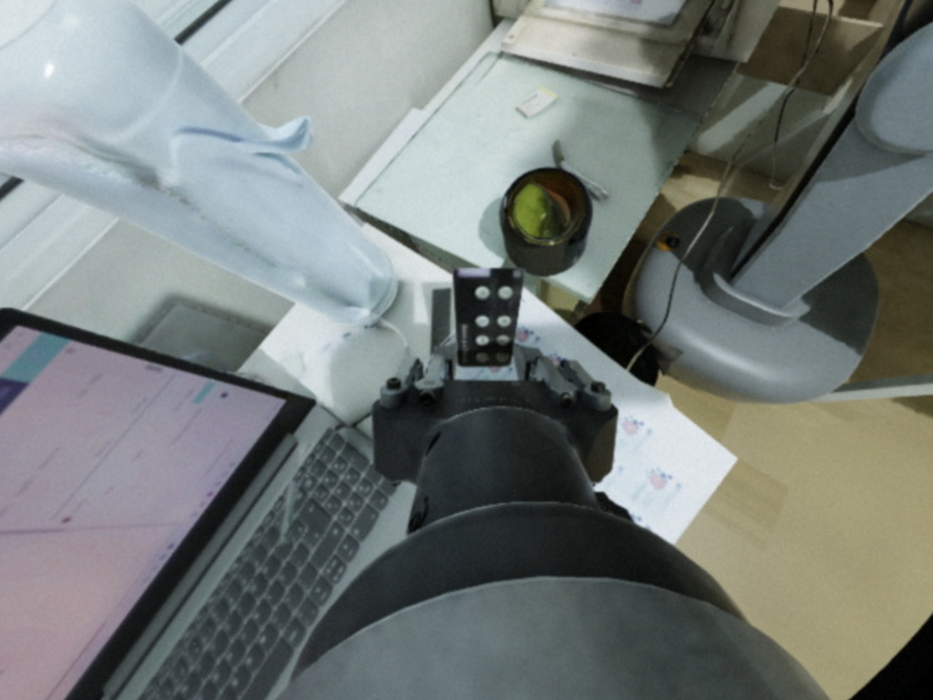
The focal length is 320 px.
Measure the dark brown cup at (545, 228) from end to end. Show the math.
Physical size ≈ 12.3 cm
Edge pixels: (545, 166), (545, 276)
Size in pixels = 276 − 166 = 110 px
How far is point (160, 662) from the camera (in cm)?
31.6
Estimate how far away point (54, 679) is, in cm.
28.4
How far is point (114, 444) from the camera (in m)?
0.264
